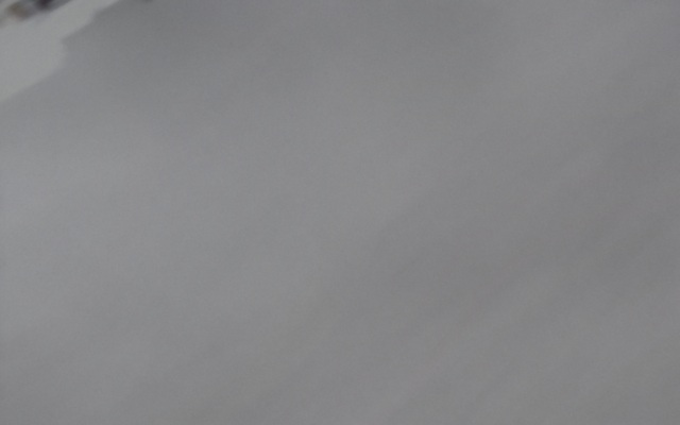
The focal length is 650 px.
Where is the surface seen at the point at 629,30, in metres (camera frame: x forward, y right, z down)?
(0.279, 0.124, -0.078)

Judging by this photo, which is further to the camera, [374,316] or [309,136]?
[374,316]

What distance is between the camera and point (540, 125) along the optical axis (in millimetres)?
287

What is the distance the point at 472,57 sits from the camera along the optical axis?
24.8 centimetres

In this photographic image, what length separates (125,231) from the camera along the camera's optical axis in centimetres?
21.8

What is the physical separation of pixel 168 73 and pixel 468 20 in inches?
4.38

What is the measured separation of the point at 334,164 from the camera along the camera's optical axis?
24.7cm

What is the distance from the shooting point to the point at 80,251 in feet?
0.702

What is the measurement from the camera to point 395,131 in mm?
252

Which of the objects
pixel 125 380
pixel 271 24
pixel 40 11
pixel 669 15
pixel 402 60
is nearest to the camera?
pixel 40 11

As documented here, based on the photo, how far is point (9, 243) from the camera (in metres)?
0.197

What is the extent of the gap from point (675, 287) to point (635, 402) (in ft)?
0.209

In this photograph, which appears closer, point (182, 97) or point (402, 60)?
point (182, 97)

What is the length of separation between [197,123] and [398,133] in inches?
3.30

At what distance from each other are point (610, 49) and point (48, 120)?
8.90 inches

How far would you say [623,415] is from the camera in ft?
1.065

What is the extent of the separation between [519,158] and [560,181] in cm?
3.1

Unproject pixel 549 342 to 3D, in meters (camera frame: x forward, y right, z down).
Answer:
(0.334, 0.107, 0.067)

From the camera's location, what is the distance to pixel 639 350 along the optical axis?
0.335 meters

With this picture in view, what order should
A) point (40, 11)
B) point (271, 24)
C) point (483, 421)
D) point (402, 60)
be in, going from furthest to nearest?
point (483, 421), point (402, 60), point (271, 24), point (40, 11)

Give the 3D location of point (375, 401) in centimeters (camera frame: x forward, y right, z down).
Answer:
(31.8, 1.7, 9.2)

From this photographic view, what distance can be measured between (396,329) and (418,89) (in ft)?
0.396
